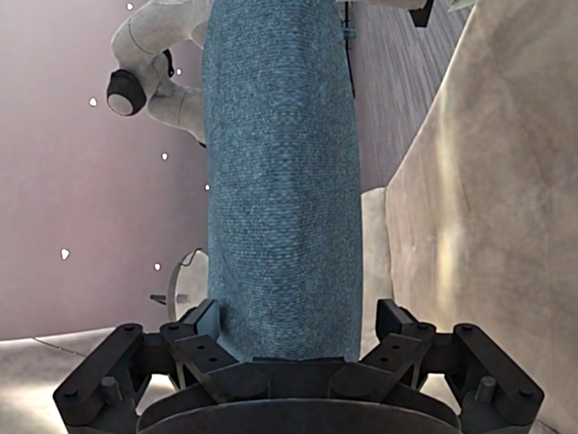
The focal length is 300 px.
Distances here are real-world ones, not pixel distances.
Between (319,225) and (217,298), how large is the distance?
0.247 feet

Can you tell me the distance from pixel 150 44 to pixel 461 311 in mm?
753

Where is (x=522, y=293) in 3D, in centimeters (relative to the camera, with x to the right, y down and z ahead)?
(26.5, 8.9, 26.1)

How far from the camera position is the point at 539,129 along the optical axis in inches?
8.80

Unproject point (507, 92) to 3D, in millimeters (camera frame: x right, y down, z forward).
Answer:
(256, -147, 265)

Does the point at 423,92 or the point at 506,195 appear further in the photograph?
the point at 423,92

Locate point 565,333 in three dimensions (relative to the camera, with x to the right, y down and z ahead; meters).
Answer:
(0.261, 0.112, 0.183)

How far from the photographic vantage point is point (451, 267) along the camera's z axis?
496mm

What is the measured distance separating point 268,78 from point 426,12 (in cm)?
46.2

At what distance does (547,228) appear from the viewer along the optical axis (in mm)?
226

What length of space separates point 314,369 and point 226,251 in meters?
0.06

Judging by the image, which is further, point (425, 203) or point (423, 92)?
point (423, 92)

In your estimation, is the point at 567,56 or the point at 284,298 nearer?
the point at 284,298

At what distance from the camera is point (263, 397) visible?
6.1 cm

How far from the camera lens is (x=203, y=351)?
8.4 cm

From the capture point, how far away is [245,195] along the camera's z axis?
119 mm

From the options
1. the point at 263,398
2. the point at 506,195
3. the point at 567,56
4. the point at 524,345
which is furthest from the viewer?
the point at 506,195

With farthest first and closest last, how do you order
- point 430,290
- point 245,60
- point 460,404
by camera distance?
point 430,290 > point 245,60 > point 460,404

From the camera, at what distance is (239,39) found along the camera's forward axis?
0.378 feet

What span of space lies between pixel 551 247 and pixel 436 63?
1471 millimetres

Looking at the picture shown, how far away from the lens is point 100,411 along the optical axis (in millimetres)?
61

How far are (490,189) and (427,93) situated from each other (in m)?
1.49

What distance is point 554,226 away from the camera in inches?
8.44
